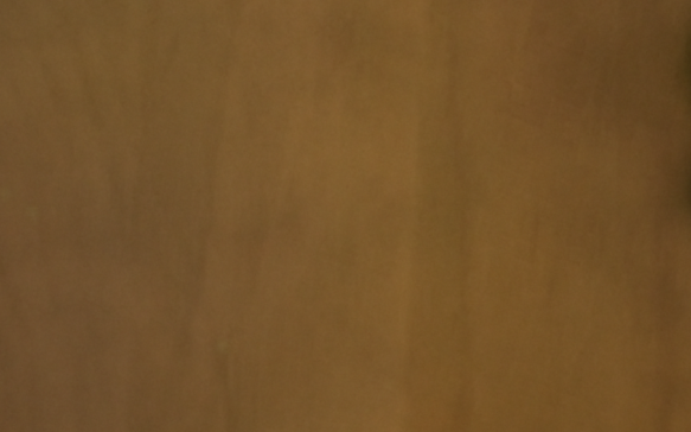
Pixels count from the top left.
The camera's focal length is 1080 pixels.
[request] Camera-to-spot at pixel (381,319) range? Round it.
[reply] 27 cm
[request] How far does the spot at pixel (386,326) lie from the point of view of this shot? Round it.
[reply] 27 cm
[request] Camera-to-spot at pixel (456,260) range? Round it.
[reply] 27 cm
[request] Depth estimate for the spot at pixel (72,270), please. Round it.
[reply] 27 cm
[request] does the camera sit more than 40 cm from the spot at pixel (37,310)
[reply] no
